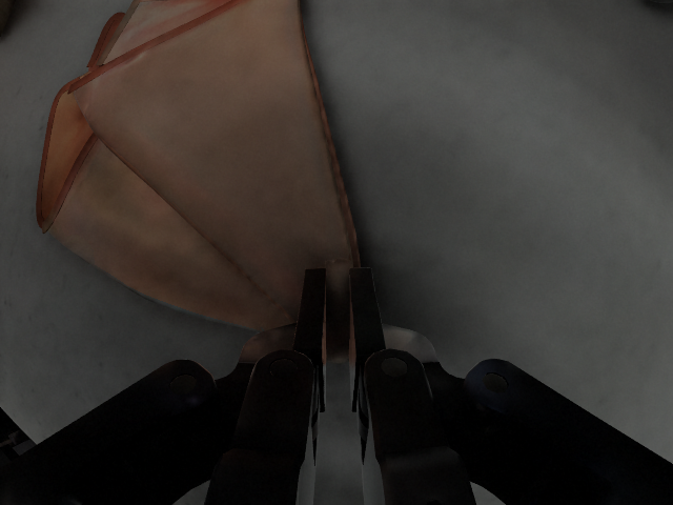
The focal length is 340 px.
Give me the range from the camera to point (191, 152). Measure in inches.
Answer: 4.4 inches
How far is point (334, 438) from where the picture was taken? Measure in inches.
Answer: 4.4 inches
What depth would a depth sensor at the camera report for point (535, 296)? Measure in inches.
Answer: 4.4 inches
